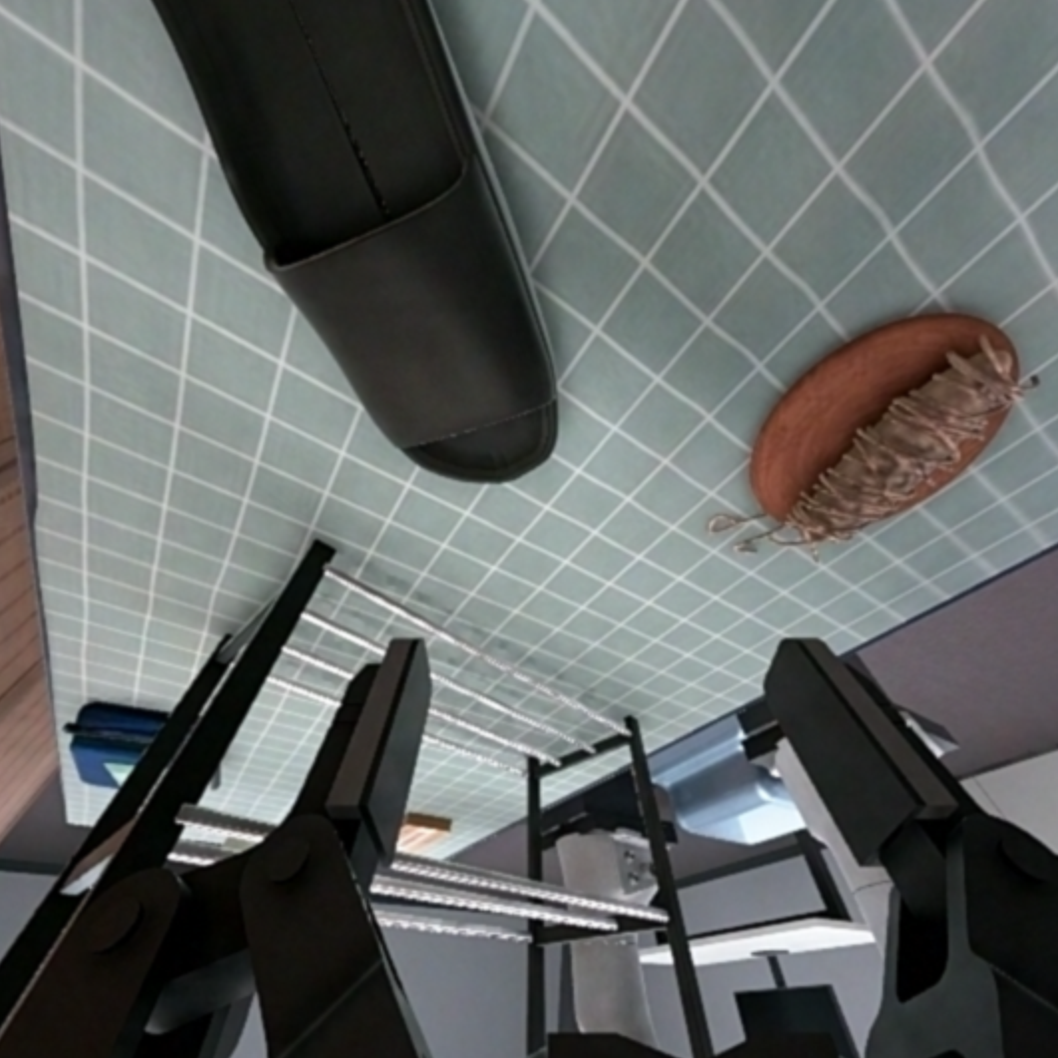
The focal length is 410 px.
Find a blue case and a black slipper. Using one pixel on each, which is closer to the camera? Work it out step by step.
Blue case: at (138, 726), depth ≈ 47.0 cm
Black slipper: at (305, 36), depth ≈ 14.4 cm
Comparison: 14.4 < 47.0
Closer: black slipper
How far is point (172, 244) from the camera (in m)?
0.201
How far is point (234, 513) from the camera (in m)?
0.304
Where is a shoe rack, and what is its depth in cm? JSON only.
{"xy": [102, 857], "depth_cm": 20.7}
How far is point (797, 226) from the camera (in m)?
0.199
